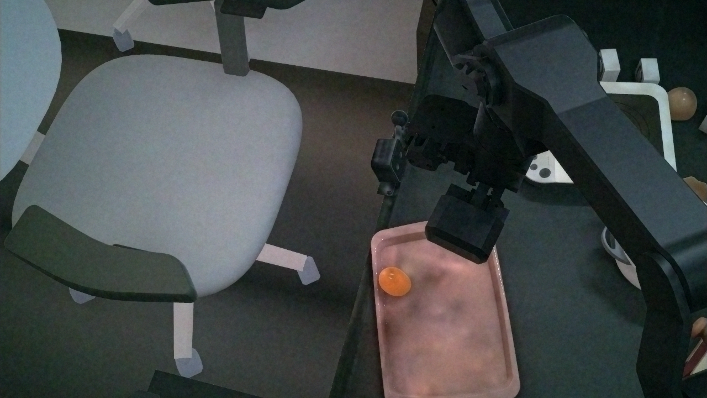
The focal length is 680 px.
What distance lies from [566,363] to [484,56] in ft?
1.37

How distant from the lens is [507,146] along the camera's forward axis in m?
0.54

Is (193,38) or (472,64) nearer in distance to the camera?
(472,64)

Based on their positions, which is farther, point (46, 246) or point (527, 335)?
point (46, 246)

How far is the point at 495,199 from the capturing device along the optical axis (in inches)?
24.47

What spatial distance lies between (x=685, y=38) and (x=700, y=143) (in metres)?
0.17

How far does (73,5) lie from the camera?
2.16 meters

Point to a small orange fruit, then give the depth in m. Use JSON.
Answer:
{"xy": [394, 278], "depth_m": 0.787}

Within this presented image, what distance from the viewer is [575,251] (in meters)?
0.82

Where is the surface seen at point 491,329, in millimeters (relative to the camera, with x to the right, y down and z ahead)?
(158, 149, 783)

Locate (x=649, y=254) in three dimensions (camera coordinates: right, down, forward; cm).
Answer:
(15.4, 2.9, 35.7)

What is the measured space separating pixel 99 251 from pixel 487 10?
0.67 metres

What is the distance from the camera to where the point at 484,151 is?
57.0 cm

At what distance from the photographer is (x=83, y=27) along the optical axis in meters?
2.11

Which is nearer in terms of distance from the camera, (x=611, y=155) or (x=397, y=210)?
(x=611, y=155)

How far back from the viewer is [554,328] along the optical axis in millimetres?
779

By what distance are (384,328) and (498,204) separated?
0.24 metres

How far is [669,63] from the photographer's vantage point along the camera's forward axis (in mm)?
931
